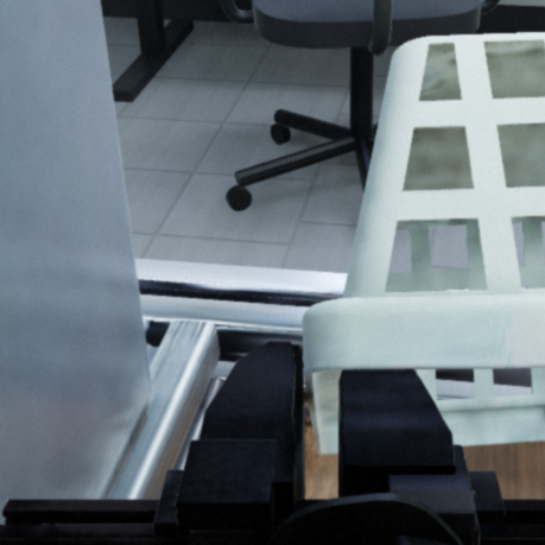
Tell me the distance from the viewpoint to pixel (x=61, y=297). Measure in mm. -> approximately 220 millimetres
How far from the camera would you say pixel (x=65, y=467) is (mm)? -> approximately 231 millimetres
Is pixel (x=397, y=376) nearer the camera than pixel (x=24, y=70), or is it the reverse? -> pixel (x=397, y=376)
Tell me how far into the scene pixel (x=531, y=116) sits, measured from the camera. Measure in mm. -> approximately 166 millimetres
